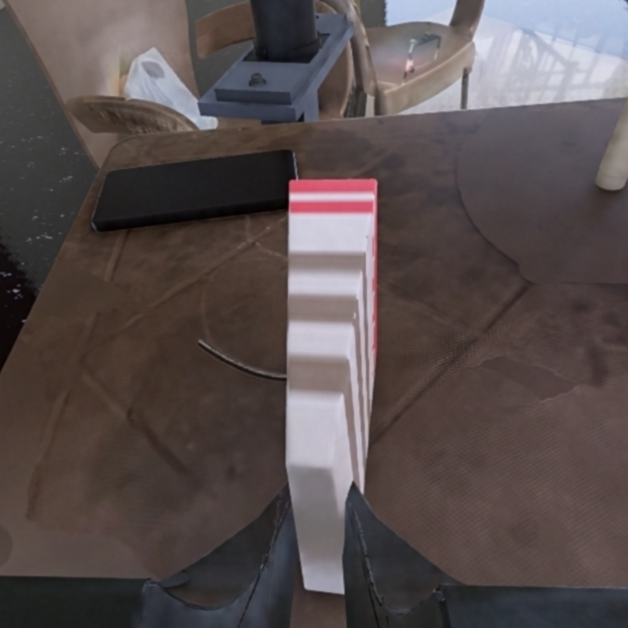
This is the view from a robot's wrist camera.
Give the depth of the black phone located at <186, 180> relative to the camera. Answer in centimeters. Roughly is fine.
38 cm.
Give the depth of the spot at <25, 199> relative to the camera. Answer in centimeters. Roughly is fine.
171 cm.
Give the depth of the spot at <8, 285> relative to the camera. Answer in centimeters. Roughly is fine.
139 cm.
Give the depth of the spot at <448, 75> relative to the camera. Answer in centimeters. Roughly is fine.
130 cm.
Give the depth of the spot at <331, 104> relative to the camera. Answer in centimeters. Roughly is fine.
109 cm.
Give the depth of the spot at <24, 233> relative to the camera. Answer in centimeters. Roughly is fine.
157 cm.
